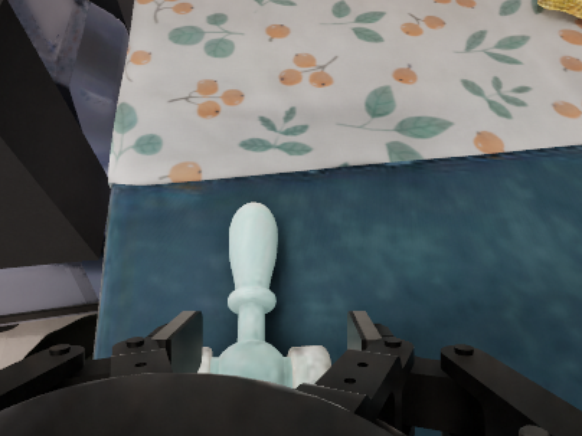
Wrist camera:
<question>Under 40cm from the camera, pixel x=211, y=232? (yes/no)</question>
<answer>Yes</answer>
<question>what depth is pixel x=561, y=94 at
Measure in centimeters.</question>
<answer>Relative to the camera, pixel x=561, y=94 sits at a depth of 34.7cm.</answer>
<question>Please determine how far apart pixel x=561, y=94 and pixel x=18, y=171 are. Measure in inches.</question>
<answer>The actual distance between pixel x=561, y=94 and pixel x=18, y=171 is close to 21.6in.</answer>
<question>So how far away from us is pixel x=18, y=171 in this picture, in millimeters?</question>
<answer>Along the camera's viewing axis, pixel x=18, y=171 is 454mm out.</answer>
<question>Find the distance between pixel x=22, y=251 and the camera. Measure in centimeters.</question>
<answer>Pixel x=22, y=251 is at a depth of 59.0cm.</answer>
